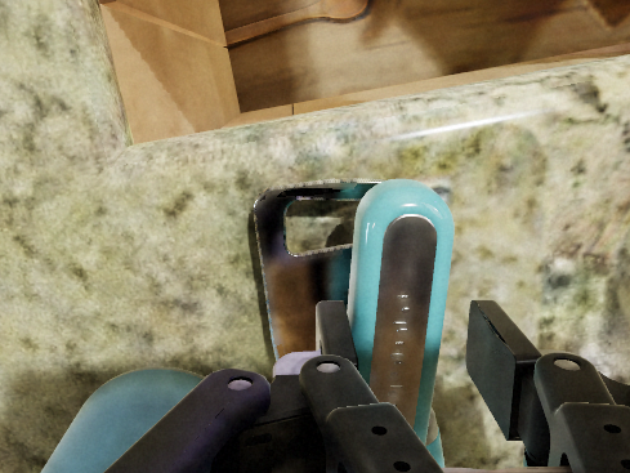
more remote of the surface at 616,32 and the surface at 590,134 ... surface at 616,32
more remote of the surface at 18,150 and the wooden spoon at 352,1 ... wooden spoon at 352,1
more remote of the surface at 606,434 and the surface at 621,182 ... surface at 621,182
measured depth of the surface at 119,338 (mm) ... 205
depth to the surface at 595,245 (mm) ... 203
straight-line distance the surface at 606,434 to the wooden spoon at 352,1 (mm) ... 966
